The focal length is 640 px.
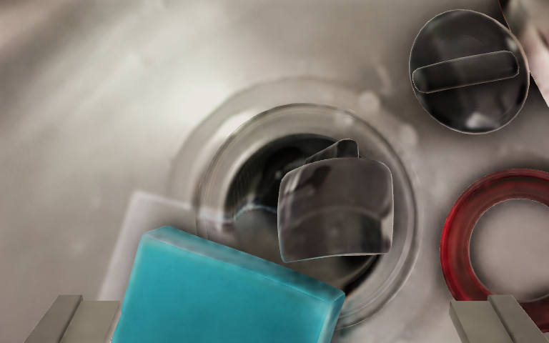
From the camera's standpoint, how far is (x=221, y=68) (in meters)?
0.262

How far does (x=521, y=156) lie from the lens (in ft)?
0.761

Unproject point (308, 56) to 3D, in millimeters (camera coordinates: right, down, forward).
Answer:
(13, -45, 252)

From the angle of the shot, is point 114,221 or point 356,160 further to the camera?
point 114,221

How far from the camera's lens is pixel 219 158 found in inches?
10.71

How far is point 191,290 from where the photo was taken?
0.822 feet

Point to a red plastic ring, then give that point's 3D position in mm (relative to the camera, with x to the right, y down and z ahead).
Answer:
(454, 234), at (66, 23, 233)

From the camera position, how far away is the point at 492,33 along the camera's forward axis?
0.658ft

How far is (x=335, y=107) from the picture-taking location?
255mm

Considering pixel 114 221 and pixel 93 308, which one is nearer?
pixel 93 308

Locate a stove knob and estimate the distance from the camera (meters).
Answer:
(470,64), 0.198 meters

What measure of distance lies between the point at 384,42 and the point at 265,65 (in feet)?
0.158

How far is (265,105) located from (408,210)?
0.071 m

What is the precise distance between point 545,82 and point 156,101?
0.497 ft

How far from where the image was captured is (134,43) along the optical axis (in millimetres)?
267

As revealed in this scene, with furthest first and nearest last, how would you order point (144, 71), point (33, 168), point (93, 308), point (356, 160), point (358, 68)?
point (33, 168)
point (144, 71)
point (358, 68)
point (356, 160)
point (93, 308)

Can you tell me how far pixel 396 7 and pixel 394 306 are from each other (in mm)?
114

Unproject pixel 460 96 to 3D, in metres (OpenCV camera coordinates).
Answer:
(0.060, -0.024, 0.206)

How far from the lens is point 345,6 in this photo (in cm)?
24.5
